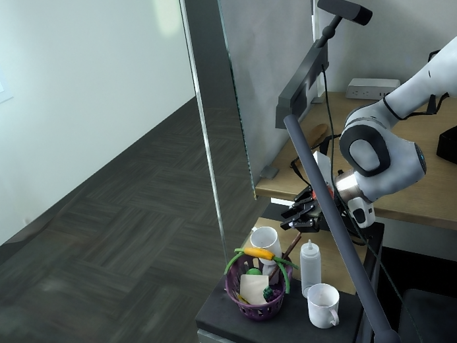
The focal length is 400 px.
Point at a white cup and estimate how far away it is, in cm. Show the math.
Position in the image: (264, 237)
Edge pixels: (252, 233), (280, 244)
Size in the image = √((280 - 252)² + (244 - 233)²) = 30 px
Real size ≈ 8.0 cm
Distance from the camera = focal length × real size / size in the image = 400 × 8.0 / 30 = 106.7 cm
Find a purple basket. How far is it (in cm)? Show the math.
Position in the image: (231, 267)
Edge pixels: (243, 314), (269, 251)
Size in the image = √((269 - 243)² + (314 - 251)²) = 68 px
Real size ≈ 18.1 cm
Distance from the camera = focal length × real size / size in the image = 400 × 18.1 / 68 = 106.5 cm
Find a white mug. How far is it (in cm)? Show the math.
Position in the image: (320, 297)
Edge pixels: (323, 283), (323, 328)
Size in the image = 328 - 283 = 45 px
Real size ≈ 10.6 cm
Distance from the camera = focal length × real size / size in the image = 400 × 10.6 / 45 = 94.2 cm
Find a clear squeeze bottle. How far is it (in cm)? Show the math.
Position in the image: (314, 267)
Edge pixels: (300, 268), (320, 268)
Size in the image = 320 - 300 = 20 px
Real size ≈ 4.9 cm
Distance from the camera = focal length × real size / size in the image = 400 × 4.9 / 20 = 98.0 cm
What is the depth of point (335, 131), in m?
1.368
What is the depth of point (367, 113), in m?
0.871
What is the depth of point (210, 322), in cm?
105.3
